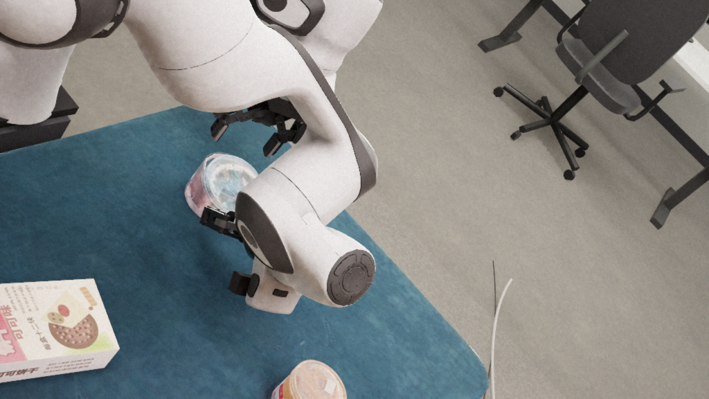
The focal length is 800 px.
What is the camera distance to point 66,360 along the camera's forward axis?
0.897 m

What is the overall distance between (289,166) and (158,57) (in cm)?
23.9

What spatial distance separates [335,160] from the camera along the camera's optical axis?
909mm

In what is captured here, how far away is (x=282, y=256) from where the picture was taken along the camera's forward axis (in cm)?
90.4

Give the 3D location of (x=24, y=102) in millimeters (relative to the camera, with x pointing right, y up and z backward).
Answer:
(-453, 133, -1102)

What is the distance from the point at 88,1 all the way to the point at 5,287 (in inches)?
16.93

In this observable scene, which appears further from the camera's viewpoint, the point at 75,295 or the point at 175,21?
the point at 75,295

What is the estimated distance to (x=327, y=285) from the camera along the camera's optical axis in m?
0.893

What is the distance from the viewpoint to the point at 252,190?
89.7 centimetres

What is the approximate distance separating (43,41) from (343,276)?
16.43 inches

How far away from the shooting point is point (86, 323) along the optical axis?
0.930 m

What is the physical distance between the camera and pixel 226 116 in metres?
1.173

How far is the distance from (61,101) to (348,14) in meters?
0.462

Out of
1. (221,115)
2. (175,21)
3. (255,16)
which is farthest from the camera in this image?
(221,115)

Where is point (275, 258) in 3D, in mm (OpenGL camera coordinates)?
(-89, -67, -907)

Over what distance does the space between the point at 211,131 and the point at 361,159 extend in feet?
1.172

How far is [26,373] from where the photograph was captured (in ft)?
2.883

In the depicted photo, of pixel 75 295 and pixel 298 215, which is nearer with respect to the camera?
pixel 298 215

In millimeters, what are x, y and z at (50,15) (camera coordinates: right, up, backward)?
(-224, 135, -592)

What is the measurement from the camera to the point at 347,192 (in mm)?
923

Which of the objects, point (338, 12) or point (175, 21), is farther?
point (338, 12)

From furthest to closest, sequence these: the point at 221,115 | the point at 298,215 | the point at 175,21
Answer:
the point at 221,115, the point at 298,215, the point at 175,21

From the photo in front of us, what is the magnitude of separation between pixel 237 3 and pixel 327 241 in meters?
0.299
